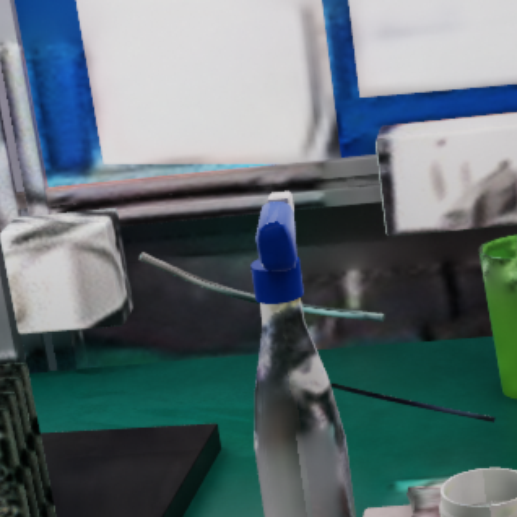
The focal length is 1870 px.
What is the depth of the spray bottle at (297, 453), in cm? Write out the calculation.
Physical span ≈ 6.1 cm
Opposite edges: (256, 459), (346, 446)
Span in the image = √((346 − 256)² + (459 − 446)²) = 91 px
Depth = focal length × physical span ÷ span in the image = 1870 × 6.1 ÷ 91 = 125.4 cm
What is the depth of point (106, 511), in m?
1.433
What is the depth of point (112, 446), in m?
1.553
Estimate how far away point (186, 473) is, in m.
1.476
